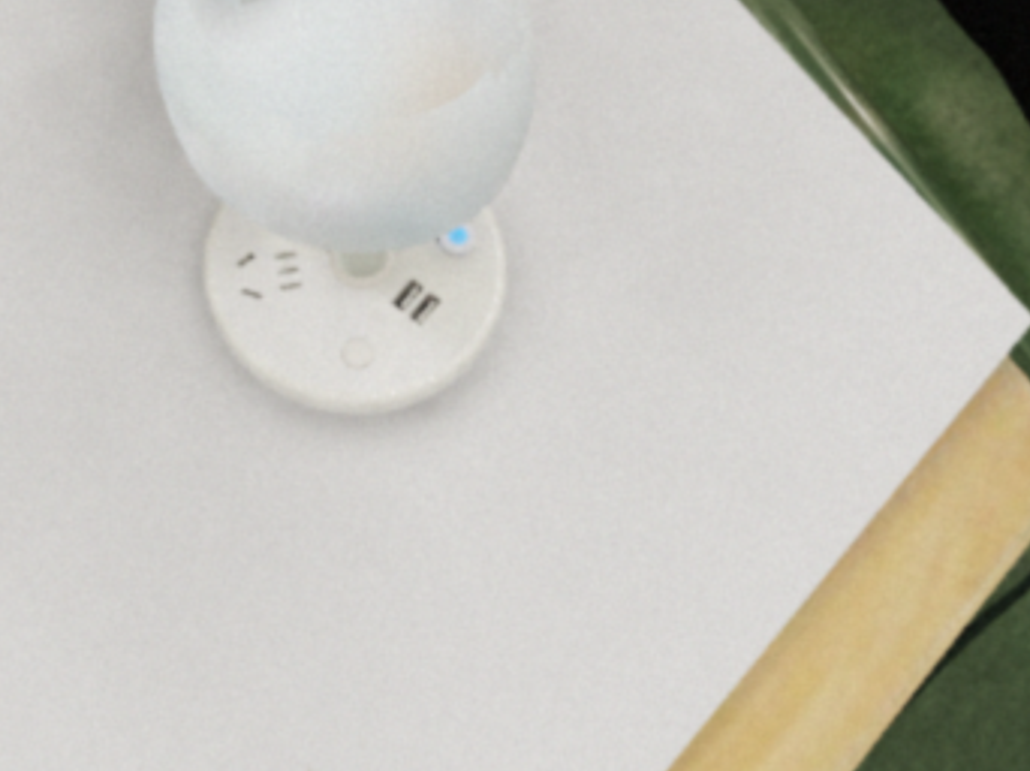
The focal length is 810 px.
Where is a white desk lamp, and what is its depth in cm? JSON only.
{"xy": [320, 82], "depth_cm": 16.2}
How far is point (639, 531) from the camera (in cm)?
34.5
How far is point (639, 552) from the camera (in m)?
0.342
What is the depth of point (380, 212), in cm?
18.4
